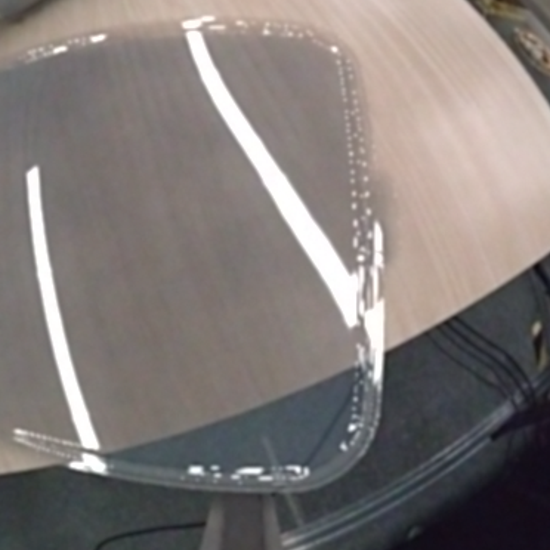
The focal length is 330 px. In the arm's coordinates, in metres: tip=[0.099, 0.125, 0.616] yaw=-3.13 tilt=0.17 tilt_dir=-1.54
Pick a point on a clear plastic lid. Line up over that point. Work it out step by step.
Clear plastic lid: pixel (77, 287)
Spot straight below the gripper: (244, 360)
Gap right in the picture ≈ -0.071 m
Gap up in the picture ≈ 0.095 m
Picture right, in the arm's axes = (cos(yaw), sin(yaw)) = (cos(-3.13), sin(-3.13)) = (-1.000, -0.012)
Picture up, in the arm's axes = (-sin(yaw), cos(yaw)) = (0.012, -1.000)
Move = gap right * picture right + gap up * picture up = -0.071 * (-1.000, -0.012) + 0.095 * (0.012, -1.000) = (0.072, -0.094) m
Goal = tip + move = (0.099, 0.125) + (0.072, -0.094) = (0.171, 0.031) m
Distance to move = sqrt(0.072^2 + (-0.094)^2) = 0.118 m
Lined up before moving (within 0.02 m)? 0.118 >= 0.02, so no
